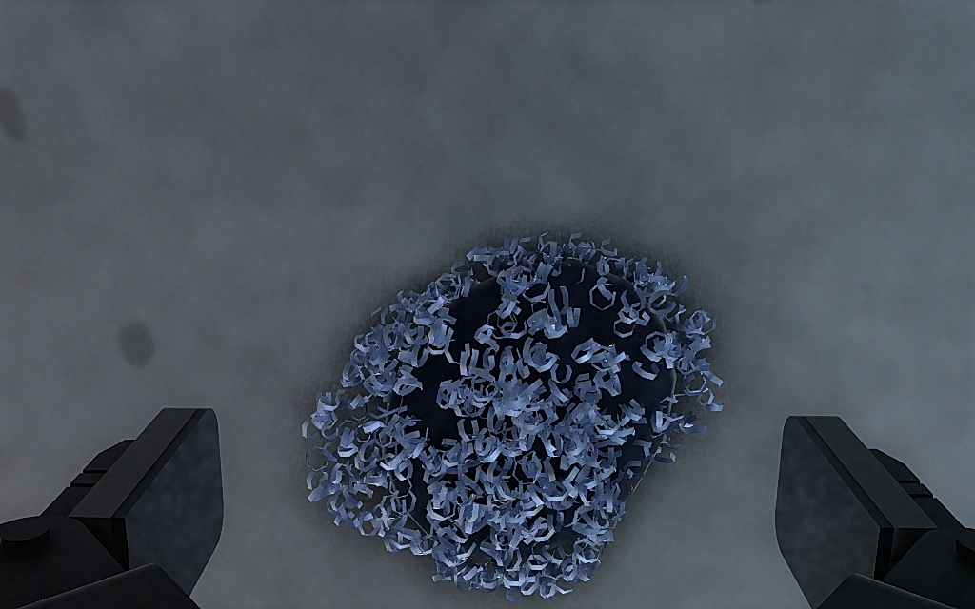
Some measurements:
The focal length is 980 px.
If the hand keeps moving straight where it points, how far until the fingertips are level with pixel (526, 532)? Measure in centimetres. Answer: Roughly 1.3 cm ahead of the tips.
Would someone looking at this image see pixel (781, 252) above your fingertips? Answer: Yes.
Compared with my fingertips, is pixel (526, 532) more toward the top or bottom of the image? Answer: Pixel (526, 532) is closer to the bottom edge than the fingertips.
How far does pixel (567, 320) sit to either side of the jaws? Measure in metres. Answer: About 0.012 m right, I think.
